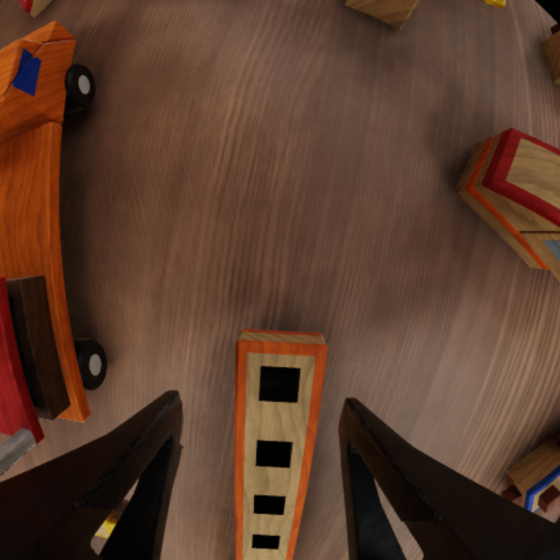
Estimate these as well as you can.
> What is the separation between the fingertips and the orange-trimmed wooden block seen at x=535, y=260, in inches? Format: JSON
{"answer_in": 5.7}
> What is the separation between the fingertips and the red-trimmed wooden toy seen at x=524, y=201, in inches? Format: JSON
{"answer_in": 4.7}
> What is the separation between the fingertips and the orange-trimmed wooden beam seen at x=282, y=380, in inches? Format: JSON
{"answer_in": 0.9}
> What is the separation between the fingertips and the spot at pixel x=8, y=270, in inches? Format: JSON
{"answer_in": 4.6}
> What is the separation between the fingertips and the spot at pixel x=424, y=87, in inches? Format: JSON
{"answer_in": 6.2}
> What is the separation between the fingertips and the spot at pixel x=519, y=366, in inches? Format: JSON
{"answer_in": 5.9}
